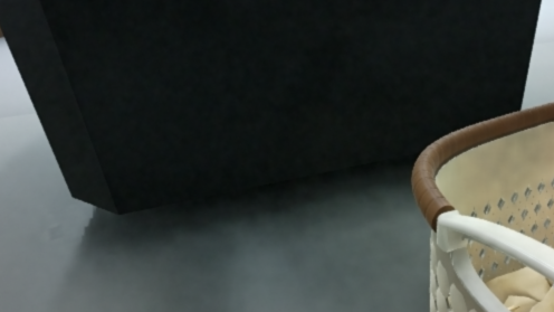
What's the depth of the point at column 58, row 232 in this frame? Tell me briefly.
About 430 mm from the camera.
Could you figure out which of the point at column 139, row 152 and the point at column 37, row 183 is farther away? Tell me briefly.
The point at column 37, row 183, it's more distant.
the camera and the point at column 427, row 91 more than 200 mm apart? Reply YES or NO.
YES
